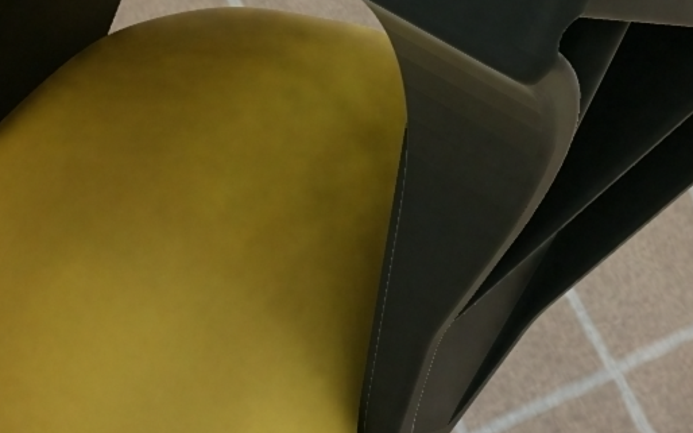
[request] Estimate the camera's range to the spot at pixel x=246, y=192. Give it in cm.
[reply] 31.5 cm
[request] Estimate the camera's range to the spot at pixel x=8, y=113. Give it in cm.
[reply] 34.0 cm
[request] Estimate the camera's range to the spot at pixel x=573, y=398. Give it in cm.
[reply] 62.7 cm
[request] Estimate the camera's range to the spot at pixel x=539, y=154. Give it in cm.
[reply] 26.1 cm
